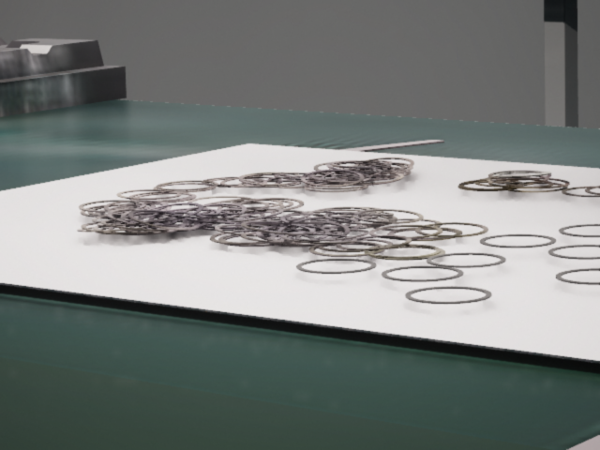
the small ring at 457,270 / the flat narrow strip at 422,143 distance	0.26 meters
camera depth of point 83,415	0.39 meters
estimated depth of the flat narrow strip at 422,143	0.75 meters
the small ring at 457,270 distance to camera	0.49 meters
